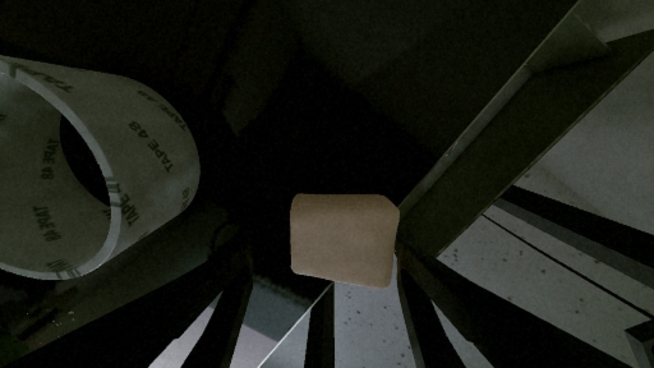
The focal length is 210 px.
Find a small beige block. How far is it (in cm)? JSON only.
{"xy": [369, 224], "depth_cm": 9.5}
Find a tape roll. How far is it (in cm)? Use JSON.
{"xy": [32, 105], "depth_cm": 9.3}
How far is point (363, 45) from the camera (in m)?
0.094
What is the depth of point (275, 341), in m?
0.148
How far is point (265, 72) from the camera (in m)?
0.098
